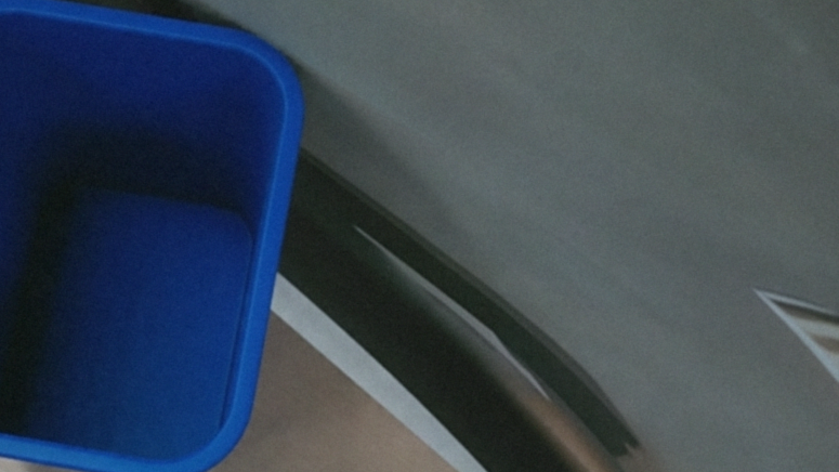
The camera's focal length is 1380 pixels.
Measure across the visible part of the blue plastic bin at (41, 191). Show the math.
Actual span ≈ 24.0 cm
Edge pixels: (37, 464), (118, 9)
Span in the image = √((118 − 37)² + (464 − 9)²) = 462 px
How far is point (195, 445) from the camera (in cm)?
91.1
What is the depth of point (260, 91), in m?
0.753
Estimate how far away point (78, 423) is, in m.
0.913
